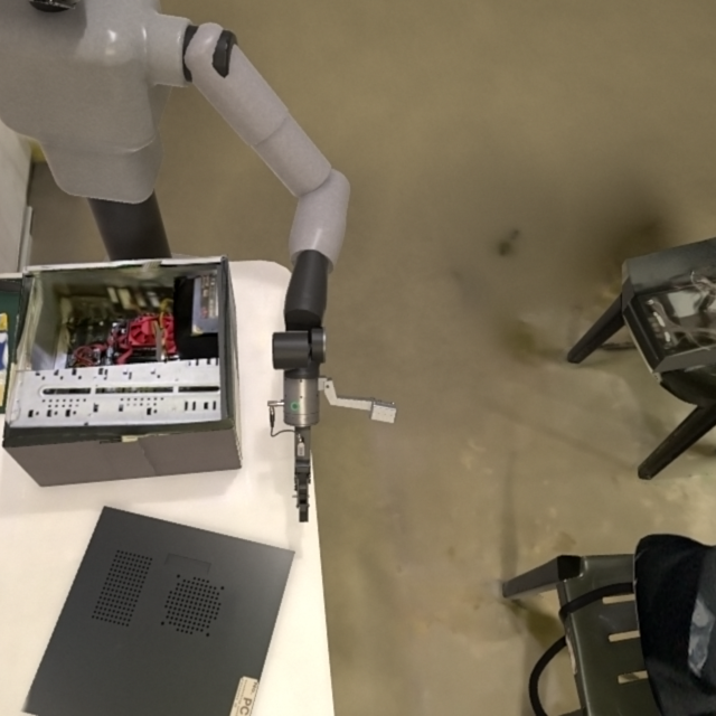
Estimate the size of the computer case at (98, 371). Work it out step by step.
True size ≈ 36.0 cm
Edges: (10, 377), (238, 364)
Size in pixels = √((238 - 10)² + (377 - 364)²) = 228 px
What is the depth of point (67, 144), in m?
1.236
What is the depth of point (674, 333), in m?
1.844
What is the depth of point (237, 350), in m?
1.412
